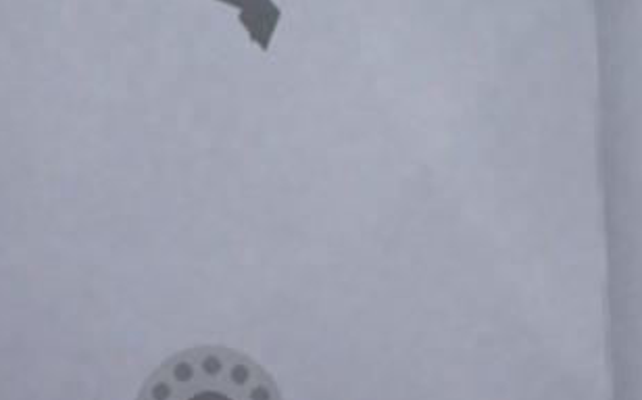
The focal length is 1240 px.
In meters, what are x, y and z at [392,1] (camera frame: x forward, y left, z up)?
(0.124, -0.007, 0.020)

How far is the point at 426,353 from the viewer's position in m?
0.115

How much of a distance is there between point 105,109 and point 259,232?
19 millimetres

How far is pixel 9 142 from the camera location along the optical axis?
4.68 inches

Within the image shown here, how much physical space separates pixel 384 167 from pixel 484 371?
2.1cm

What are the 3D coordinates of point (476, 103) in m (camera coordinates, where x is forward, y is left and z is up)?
(0.121, -0.015, 0.009)

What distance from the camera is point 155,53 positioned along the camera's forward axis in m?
0.122

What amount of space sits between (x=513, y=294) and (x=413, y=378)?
12 mm

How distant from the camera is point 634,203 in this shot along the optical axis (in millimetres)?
157

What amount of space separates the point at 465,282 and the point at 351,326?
0.011m

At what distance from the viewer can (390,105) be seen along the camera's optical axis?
12.1 centimetres

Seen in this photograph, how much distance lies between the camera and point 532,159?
0.120 meters

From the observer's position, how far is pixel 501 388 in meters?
0.115

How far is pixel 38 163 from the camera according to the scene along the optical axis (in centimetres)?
11.8

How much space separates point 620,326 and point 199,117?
2.45 inches

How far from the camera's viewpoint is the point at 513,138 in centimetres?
12.1

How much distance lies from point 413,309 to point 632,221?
50 mm

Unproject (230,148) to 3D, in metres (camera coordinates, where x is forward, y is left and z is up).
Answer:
(0.119, 0.009, 0.005)
